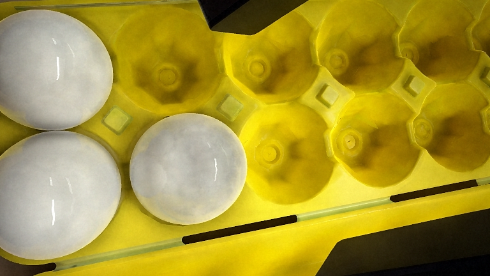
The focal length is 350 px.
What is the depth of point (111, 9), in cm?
14.5
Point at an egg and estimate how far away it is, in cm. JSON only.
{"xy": [184, 174], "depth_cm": 11.4}
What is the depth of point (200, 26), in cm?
15.7
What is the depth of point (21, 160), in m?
0.110
